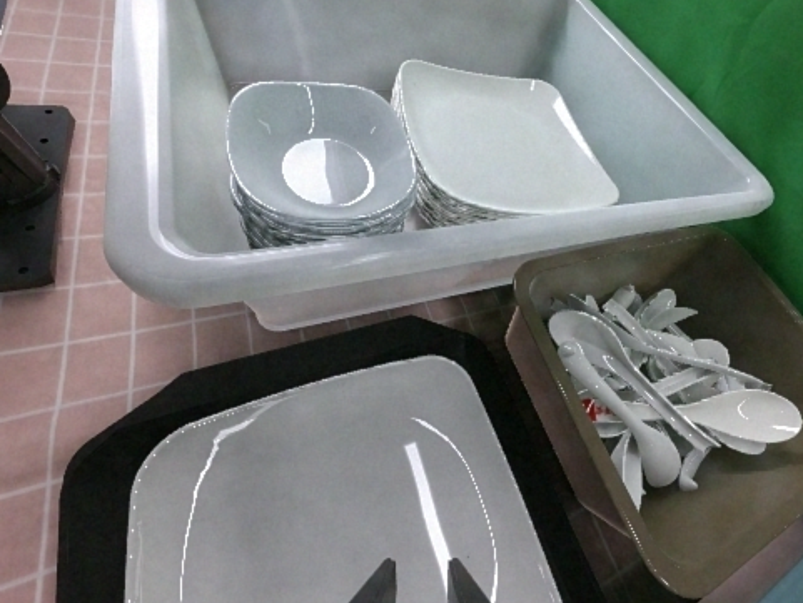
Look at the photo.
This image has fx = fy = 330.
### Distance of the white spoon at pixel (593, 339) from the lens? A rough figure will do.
~28 centimetres

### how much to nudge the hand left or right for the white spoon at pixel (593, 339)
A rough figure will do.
right 14 centimetres

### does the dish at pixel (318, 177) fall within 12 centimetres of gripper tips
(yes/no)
no

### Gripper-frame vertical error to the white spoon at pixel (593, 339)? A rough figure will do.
down 2 centimetres

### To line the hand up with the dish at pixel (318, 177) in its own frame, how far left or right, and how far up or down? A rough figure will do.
left 8 centimetres, up 11 centimetres

